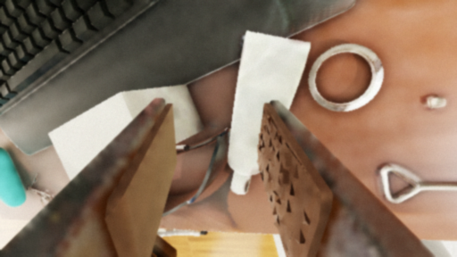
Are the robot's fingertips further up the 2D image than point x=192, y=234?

Yes

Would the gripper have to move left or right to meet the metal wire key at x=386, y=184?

Right

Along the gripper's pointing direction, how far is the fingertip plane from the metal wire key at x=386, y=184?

~47 mm

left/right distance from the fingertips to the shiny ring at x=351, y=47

87 mm to the right

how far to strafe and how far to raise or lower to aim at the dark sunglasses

4 mm to the right and 64 mm down

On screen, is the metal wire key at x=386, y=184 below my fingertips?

Yes

